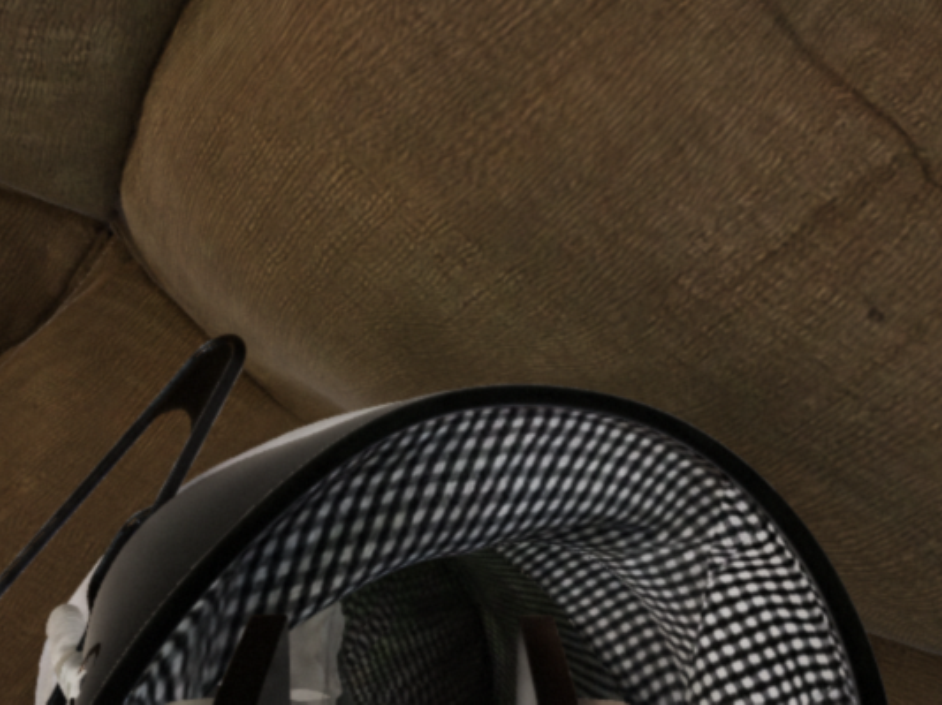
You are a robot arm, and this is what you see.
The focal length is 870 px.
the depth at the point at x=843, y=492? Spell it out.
Four hundred eighty-nine millimetres
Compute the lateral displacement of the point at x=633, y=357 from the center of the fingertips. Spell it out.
Right one hundred sixteen millimetres
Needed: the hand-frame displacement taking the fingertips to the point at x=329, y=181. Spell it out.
Left forty-eight millimetres, then up one hundred one millimetres, then forward three hundred eleven millimetres
